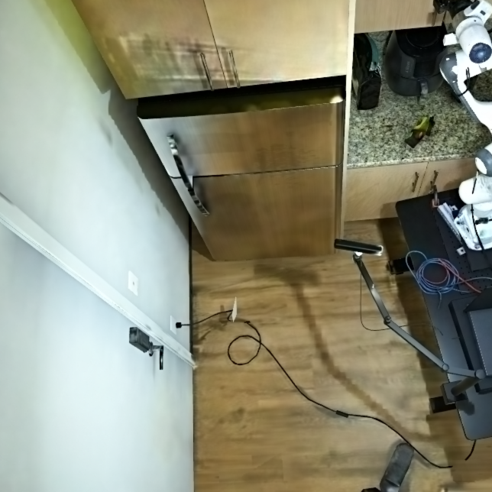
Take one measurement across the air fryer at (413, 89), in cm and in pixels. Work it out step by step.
True size ≈ 21.5 cm
Opposite edges: (391, 89), (436, 89)
Apparent size = 436 - 391 = 45 px
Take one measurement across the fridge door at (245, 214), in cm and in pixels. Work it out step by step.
True size ≈ 73.9 cm
Opposite edges: (192, 219), (341, 207)
Apparent size = √((341 - 192)² + (219 - 207)²) = 149 px
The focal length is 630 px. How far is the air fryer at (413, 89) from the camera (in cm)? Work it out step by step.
Depth = focal length · true size / apparent size = 630 · 21.5 / 45 = 301.0 cm
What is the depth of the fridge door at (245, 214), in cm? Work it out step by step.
Depth = focal length · true size / apparent size = 630 · 73.9 / 149 = 312.5 cm
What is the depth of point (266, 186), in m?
2.832
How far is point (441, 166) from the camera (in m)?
3.116
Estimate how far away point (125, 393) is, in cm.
238.0
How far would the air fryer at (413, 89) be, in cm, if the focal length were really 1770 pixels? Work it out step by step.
Depth = focal length · true size / apparent size = 1770 · 21.5 / 45 = 845.7 cm
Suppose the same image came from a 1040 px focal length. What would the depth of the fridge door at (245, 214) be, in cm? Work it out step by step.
Depth = focal length · true size / apparent size = 1040 · 73.9 / 149 = 515.8 cm
